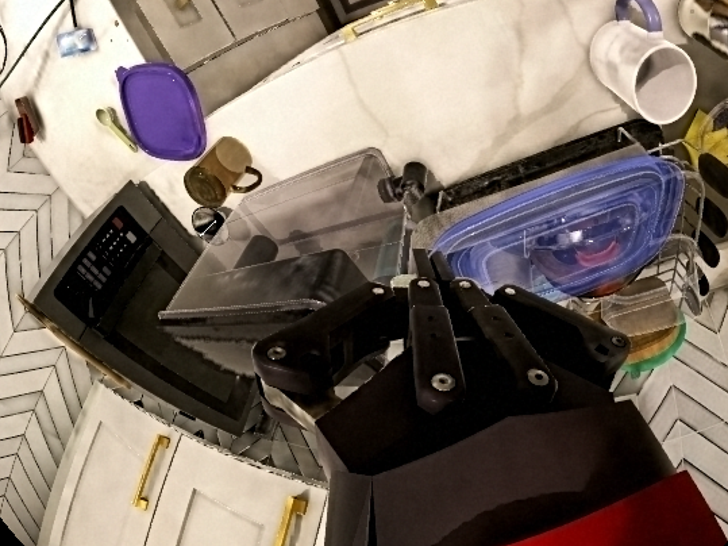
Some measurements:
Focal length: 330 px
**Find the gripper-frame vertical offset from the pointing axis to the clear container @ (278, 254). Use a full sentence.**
For the arm to point straight at the clear container @ (278, 254), its up/down shift in the end effector's frame is 5.2cm down.

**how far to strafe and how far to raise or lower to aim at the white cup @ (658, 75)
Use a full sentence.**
In the plane perpendicular to the gripper's axis, the tool must move to align with the white cup @ (658, 75) by 27.6cm to the right and 15.3cm up.

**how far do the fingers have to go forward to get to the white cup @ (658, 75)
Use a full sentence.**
Along the tool axis, the white cup @ (658, 75) sits beyond the tool tip by 10.5cm.

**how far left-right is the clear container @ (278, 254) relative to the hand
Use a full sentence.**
The side offset from the fingertips to the clear container @ (278, 254) works out to 11.7cm to the left.

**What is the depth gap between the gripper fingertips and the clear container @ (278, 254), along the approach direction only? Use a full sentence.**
The fingertips would draw level with the clear container @ (278, 254) after a forward move of 13.1cm.

